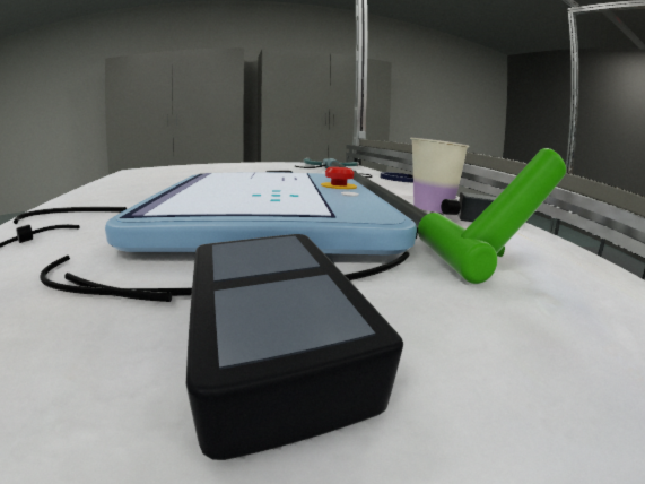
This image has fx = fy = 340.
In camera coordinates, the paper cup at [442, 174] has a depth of 39.6 centimeters.
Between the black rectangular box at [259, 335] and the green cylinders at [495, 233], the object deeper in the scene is the green cylinders.
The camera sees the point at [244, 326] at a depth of 9.3 centimeters.
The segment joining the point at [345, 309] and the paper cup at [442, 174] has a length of 33.7 centimeters.
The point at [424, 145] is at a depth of 39.4 centimeters.
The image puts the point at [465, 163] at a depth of 58.0 centimeters.
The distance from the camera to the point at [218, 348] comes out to 8.2 centimeters.
